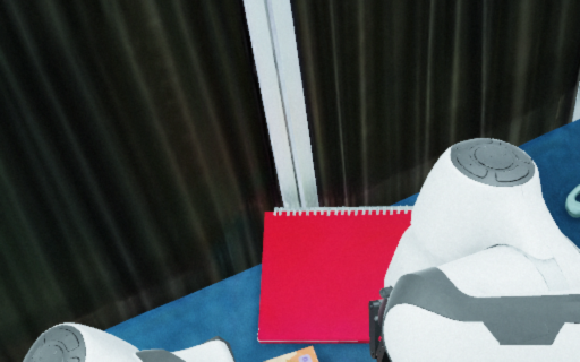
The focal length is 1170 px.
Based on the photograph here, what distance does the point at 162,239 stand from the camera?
58.78 inches

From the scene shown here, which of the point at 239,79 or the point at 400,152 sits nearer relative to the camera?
the point at 239,79

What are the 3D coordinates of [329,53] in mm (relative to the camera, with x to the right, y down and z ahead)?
(46, -149, 1363)

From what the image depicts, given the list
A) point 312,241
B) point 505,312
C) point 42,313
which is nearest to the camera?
point 505,312

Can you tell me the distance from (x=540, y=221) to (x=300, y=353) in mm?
426

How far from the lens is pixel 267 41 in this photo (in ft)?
4.17

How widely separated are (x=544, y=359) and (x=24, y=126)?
633 millimetres

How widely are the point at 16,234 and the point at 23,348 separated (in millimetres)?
256

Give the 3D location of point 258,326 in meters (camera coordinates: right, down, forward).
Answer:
(-0.036, 0.167, 1.336)

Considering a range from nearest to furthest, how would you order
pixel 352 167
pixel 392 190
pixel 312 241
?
1. pixel 312 241
2. pixel 352 167
3. pixel 392 190

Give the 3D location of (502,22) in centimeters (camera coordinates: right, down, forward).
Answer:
(27.5, -20.6, 151.1)

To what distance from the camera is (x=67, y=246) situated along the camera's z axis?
140.4cm

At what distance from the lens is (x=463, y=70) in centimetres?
154.9

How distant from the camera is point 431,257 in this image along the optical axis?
975 millimetres

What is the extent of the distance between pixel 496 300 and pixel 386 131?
0.76 meters

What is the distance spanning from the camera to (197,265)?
1588 mm

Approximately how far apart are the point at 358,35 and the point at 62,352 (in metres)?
0.61

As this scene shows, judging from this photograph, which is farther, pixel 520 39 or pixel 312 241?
pixel 520 39

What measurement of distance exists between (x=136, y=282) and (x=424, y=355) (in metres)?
0.74

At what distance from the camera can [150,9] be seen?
1.16m

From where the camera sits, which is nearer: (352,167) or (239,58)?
(239,58)

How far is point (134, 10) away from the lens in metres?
1.15

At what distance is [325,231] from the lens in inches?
54.94
